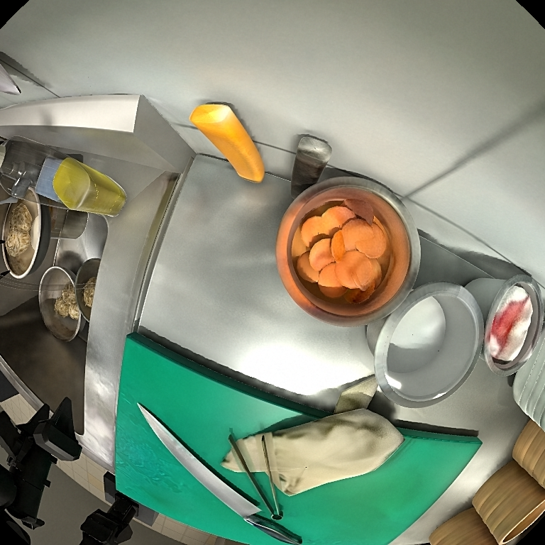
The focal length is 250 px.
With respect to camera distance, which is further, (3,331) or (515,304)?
(3,331)

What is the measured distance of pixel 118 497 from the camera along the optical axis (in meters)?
0.335

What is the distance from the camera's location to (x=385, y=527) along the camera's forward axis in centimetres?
26.5

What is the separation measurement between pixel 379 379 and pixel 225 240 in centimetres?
22.0

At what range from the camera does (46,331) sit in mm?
580

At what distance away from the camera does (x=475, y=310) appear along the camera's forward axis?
0.615ft

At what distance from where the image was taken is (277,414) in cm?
26.9

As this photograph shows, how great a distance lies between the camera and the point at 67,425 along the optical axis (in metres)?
0.224

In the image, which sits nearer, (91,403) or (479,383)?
(479,383)

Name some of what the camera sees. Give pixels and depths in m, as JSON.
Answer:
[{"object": "carrot slices", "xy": [355, 263], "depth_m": 0.215}, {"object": "round grey container", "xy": [453, 315], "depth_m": 0.187}, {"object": "steel chef knife", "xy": [204, 478], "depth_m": 0.275}, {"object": "beige cloth", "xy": [340, 449], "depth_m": 0.242}, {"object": "transparent bottle", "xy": [32, 166], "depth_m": 0.139}]

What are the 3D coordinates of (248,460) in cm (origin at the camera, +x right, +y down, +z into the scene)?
(-3.2, 25.1, 27.0)

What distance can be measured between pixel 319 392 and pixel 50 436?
34.8 centimetres

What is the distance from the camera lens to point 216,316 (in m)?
0.292

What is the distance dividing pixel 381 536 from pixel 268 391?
43.9 centimetres

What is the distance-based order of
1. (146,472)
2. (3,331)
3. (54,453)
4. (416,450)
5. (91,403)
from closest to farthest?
1. (54,453)
2. (416,450)
3. (146,472)
4. (91,403)
5. (3,331)

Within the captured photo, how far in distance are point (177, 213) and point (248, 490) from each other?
0.412 m

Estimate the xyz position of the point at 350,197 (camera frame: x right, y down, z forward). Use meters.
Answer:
(0.073, -0.070, 0.220)

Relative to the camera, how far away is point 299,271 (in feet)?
0.752
